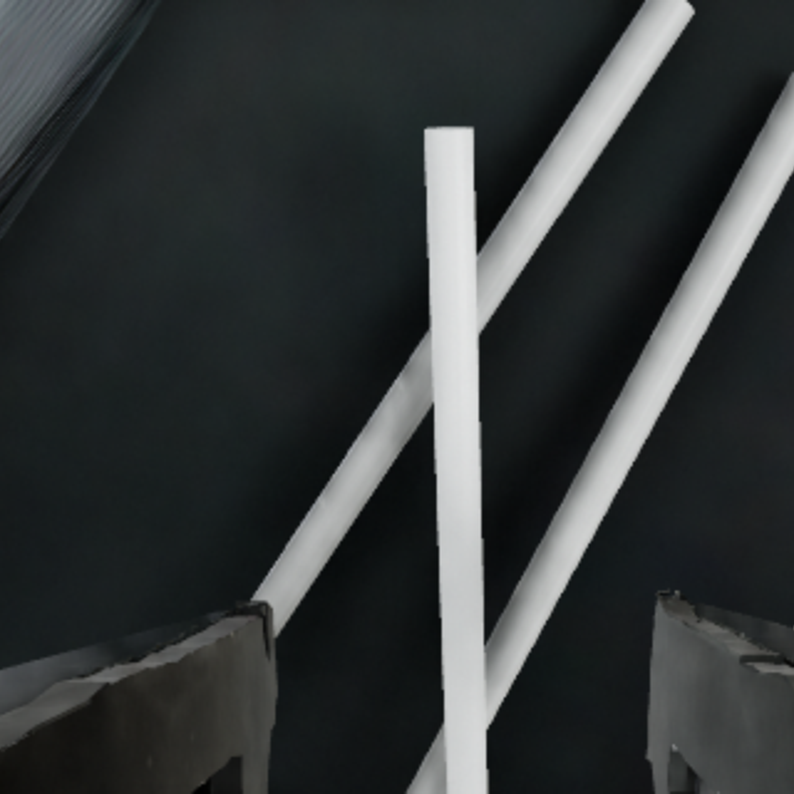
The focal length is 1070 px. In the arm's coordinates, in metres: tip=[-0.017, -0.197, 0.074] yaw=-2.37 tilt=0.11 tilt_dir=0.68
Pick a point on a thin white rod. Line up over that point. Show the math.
Thin white rod: at (758, 167)
Where the gripper would land: (499, 510)
Gap right in the picture ≈ 0.026 m
Gap up in the picture ≈ 0.040 m
Picture right, in the arm's axes = (cos(yaw), sin(yaw)) = (cos(-2.37), sin(-2.37)) = (-0.717, -0.697)
Picture up, in the arm's axes = (-sin(yaw), cos(yaw)) = (0.697, -0.717)
Move = gap right * picture right + gap up * picture up = 0.026 * (-0.717, -0.697) + 0.040 * (0.697, -0.717) = (0.009, -0.047) m
New position = tip + move = (-0.017, -0.197) + (0.009, -0.047) = (-0.008, -0.244) m
Distance to move = sqrt(0.009^2 + (-0.047)^2) = 0.048 m
Lined up before the move (within 0.02 m)? 0.048 >= 0.02, so no
